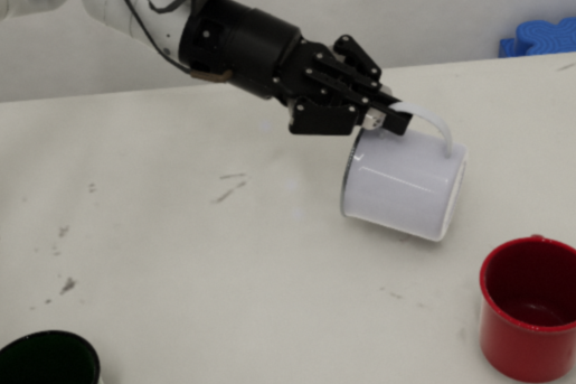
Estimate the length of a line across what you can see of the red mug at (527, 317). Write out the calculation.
Real span ≈ 12.5 cm
Endpoints: (504, 376), (558, 242)
Span in the image = √((558 − 504)² + (376 − 242)²) = 144 px
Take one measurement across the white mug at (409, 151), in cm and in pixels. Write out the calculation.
Real span ≈ 12.3 cm
Endpoints: (391, 227), (421, 106)
Span in the image = √((421 − 391)² + (227 − 106)²) = 125 px
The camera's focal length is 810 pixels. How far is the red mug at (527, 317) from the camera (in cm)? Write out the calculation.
Depth = focal length × real span ÷ span in the image = 810 × 12.5 ÷ 144 = 70.3 cm
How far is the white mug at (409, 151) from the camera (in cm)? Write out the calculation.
Depth = focal length × real span ÷ span in the image = 810 × 12.3 ÷ 125 = 79.7 cm
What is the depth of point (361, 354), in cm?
72.8
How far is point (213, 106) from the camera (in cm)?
100.1
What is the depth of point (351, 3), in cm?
117.1
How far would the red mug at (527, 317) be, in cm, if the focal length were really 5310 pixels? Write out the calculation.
Depth = focal length × real span ÷ span in the image = 5310 × 12.5 ÷ 144 = 460.9 cm
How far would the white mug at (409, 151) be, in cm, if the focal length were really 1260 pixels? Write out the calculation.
Depth = focal length × real span ÷ span in the image = 1260 × 12.3 ÷ 125 = 124.0 cm
